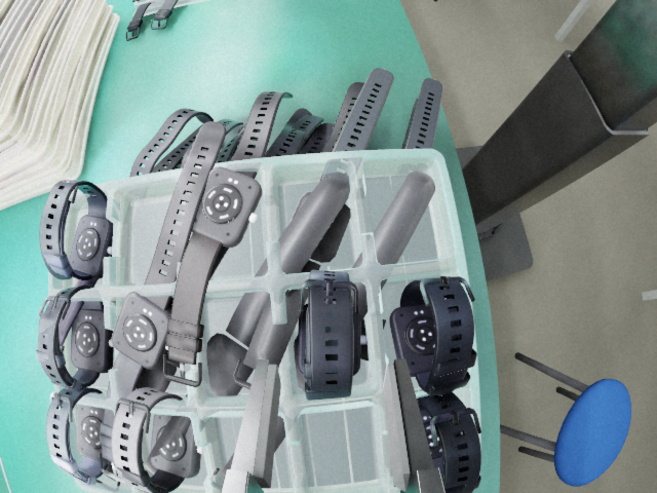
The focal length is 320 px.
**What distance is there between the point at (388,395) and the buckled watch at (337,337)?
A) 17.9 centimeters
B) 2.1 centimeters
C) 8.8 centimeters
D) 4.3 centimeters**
D)

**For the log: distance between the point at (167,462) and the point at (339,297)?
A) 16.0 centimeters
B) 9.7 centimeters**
A)

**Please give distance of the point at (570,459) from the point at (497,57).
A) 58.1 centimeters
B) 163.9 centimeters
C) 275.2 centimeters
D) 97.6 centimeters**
B)

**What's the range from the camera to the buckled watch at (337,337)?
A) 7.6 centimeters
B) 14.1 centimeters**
B)

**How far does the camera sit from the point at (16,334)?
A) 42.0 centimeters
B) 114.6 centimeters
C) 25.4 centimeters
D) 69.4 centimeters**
C)

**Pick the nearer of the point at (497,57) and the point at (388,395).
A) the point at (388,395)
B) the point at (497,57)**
A)

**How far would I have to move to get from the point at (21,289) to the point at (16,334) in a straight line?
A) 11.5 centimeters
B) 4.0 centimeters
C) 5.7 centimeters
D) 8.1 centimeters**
C)

